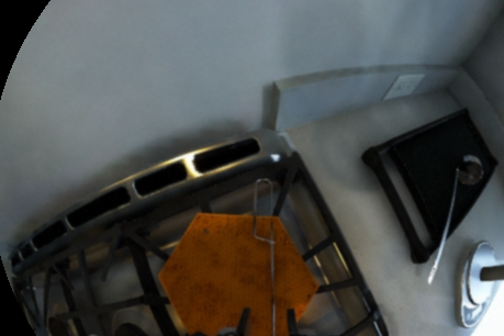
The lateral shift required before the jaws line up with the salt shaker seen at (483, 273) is 421 millimetres to the right.
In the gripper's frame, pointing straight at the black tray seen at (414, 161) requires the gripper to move up.
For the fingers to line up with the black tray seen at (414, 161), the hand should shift 267 millimetres to the right.
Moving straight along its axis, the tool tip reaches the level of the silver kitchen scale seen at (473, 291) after 80 millimetres.
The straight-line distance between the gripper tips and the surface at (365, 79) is 356 millimetres.
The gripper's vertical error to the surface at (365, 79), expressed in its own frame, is 295 millimetres up.
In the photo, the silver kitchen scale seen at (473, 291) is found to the right of the gripper.
